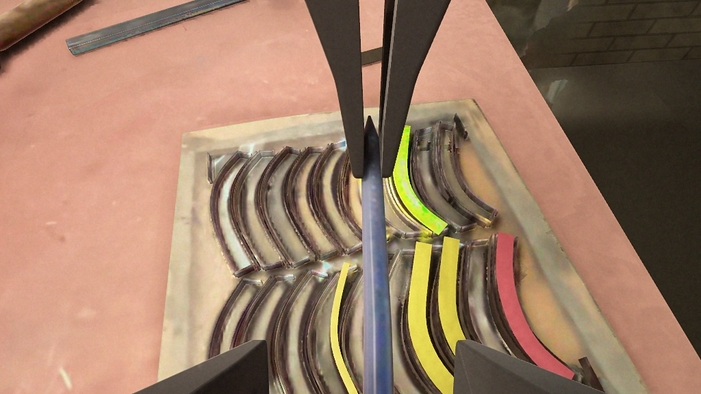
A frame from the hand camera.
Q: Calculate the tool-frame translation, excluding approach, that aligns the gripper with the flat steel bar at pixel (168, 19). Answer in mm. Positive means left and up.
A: (194, 164)
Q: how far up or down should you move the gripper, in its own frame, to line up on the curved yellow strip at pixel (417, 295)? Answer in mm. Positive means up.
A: -38
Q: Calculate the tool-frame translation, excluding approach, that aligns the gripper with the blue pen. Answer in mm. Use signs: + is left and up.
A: (-6, 17)
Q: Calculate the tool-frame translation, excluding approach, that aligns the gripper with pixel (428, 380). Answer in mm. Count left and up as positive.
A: (-34, -67)
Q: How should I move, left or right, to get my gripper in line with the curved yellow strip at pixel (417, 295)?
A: right
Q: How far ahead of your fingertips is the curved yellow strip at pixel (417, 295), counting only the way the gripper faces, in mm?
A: 112
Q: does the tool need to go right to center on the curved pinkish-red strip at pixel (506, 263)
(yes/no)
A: yes
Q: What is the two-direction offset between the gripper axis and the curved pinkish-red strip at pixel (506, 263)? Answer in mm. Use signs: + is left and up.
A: (-83, -25)
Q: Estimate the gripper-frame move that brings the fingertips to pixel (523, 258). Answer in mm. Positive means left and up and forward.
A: (-97, -25, 134)
